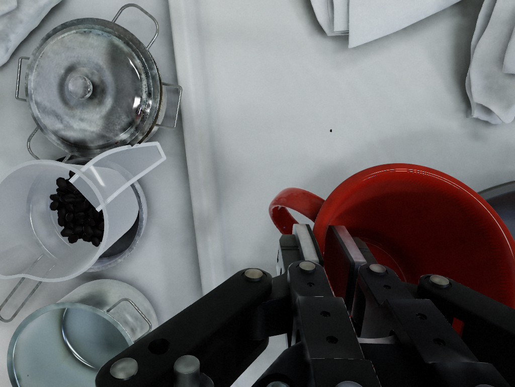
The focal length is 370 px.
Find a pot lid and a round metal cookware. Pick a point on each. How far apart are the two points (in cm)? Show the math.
Pot lid: pixel (96, 86), depth ≈ 26.4 cm
Round metal cookware: pixel (89, 21), depth ≈ 26.8 cm
Gap in the image plane ≈ 4.8 cm
Depth gap = 26.8 - 26.4 = 0.4 cm
Distance = √(gap in the image plane² + depth gap²) = √(4.8² + 0.4²) = 4.8 cm
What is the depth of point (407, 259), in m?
0.230
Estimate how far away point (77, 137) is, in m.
0.270
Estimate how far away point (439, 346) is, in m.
0.083
